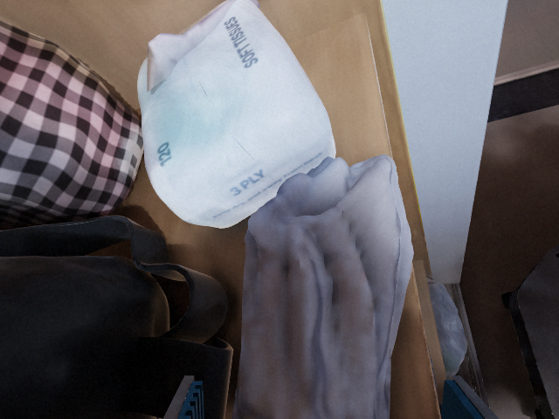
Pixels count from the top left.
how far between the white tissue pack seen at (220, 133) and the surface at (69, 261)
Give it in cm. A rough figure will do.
11 centimetres
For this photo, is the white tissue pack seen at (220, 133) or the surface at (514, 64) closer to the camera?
the white tissue pack seen at (220, 133)
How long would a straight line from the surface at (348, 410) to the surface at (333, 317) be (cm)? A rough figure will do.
3 centimetres
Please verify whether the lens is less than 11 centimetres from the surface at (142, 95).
no
